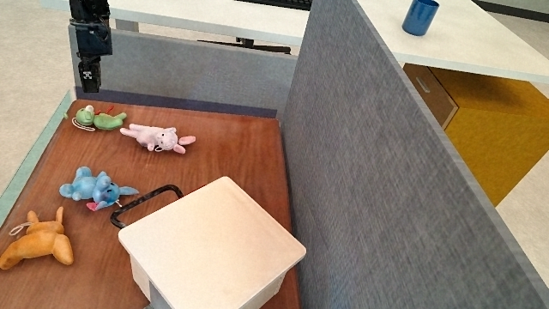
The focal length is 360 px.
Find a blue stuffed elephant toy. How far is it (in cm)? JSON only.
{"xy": [101, 190], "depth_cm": 50.3}
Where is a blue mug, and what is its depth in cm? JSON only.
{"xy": [412, 25], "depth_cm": 110.3}
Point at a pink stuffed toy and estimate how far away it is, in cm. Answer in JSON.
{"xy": [153, 136], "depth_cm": 61.6}
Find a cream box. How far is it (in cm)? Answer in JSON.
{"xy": [191, 262], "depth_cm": 37.8}
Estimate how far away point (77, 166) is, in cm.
56.8
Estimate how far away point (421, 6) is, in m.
1.064
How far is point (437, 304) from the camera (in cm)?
23.3
